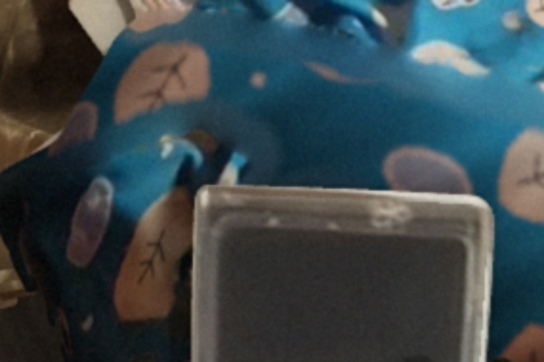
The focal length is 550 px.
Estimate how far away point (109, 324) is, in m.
0.151
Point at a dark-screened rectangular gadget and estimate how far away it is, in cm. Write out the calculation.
Pixel: (281, 338)
Edge pixels: (192, 344), (486, 356)
Size in pixels = sqrt((486 - 192)^2 + (356 - 344)^2) = 294 px
True size: about 7.5 cm
Depth = focal length * true size / size in pixels = 550 * 7.5 / 294 = 14.0 cm
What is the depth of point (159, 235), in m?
0.159
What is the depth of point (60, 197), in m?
0.169
